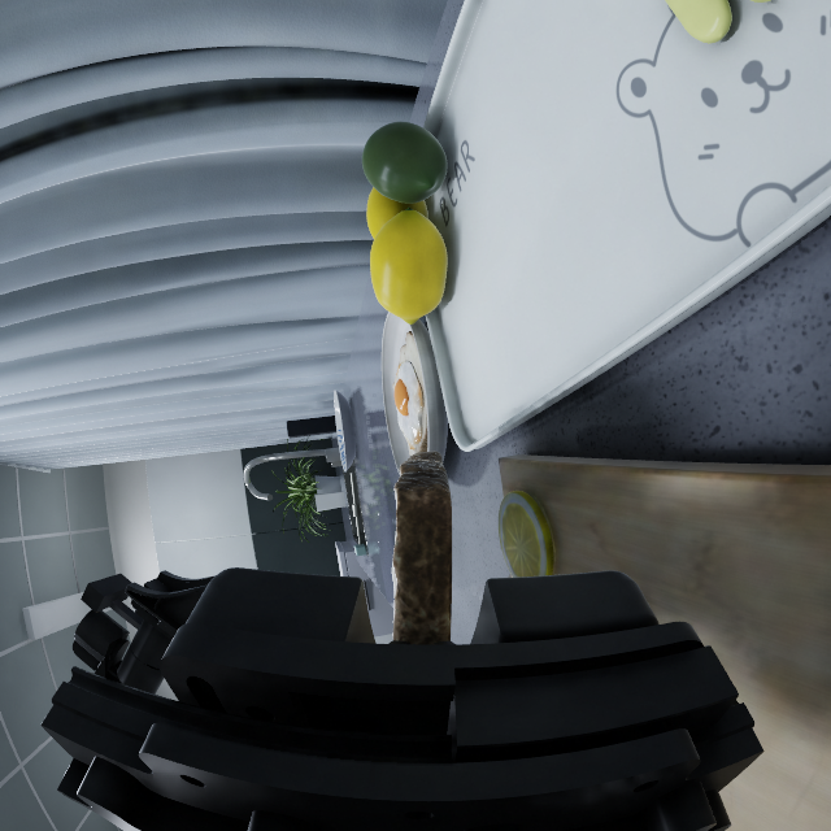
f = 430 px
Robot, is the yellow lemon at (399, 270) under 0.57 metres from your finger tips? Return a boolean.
true

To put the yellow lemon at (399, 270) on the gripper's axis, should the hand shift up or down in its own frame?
up

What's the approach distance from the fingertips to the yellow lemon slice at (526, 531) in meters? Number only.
0.075

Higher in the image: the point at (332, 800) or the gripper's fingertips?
the gripper's fingertips

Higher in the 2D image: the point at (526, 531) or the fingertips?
the point at (526, 531)

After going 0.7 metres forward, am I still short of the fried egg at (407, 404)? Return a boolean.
false

